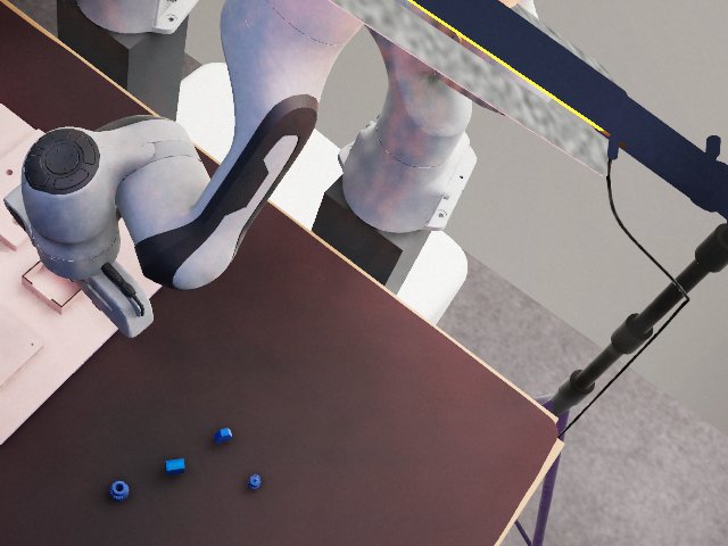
Let me know whether point <556, 441> is farther from the camera than 0.6 meters.
yes

What's the depth of point <620, 435> in this frame (meters)?
2.39 meters or so.

Point <589, 456> is how far from the camera (meters)?
Point <589, 456> sits about 2.35 meters away.

